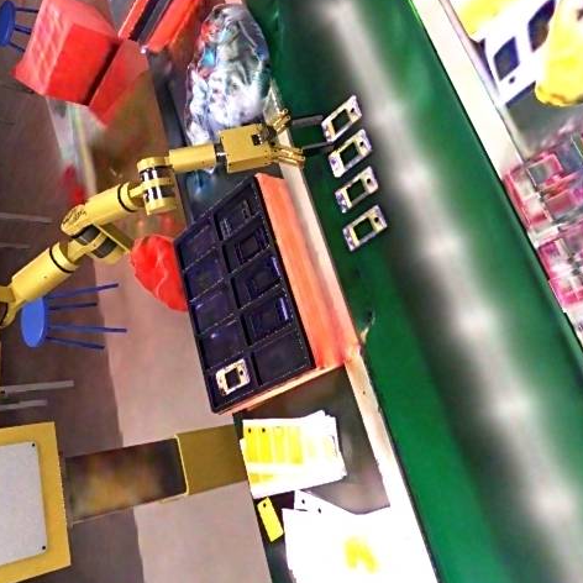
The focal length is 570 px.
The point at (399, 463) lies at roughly 1.10 metres from the camera.
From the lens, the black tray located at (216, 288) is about 1.34 metres away.
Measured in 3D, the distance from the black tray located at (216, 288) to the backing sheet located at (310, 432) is 0.38 metres.
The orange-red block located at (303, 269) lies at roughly 1.23 metres from the camera.
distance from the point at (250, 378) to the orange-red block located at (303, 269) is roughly 0.26 metres
